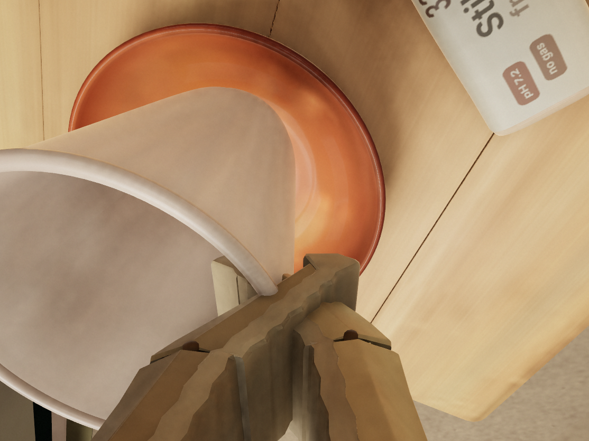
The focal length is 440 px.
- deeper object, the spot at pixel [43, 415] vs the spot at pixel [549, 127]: the spot at pixel [43, 415]
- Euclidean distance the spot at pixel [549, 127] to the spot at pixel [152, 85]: 24.8 cm
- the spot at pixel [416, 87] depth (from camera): 26.9 cm
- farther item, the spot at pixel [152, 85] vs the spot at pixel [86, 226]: the spot at pixel [152, 85]
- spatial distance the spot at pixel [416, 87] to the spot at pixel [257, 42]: 10.5 cm
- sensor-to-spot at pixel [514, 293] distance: 33.3 cm
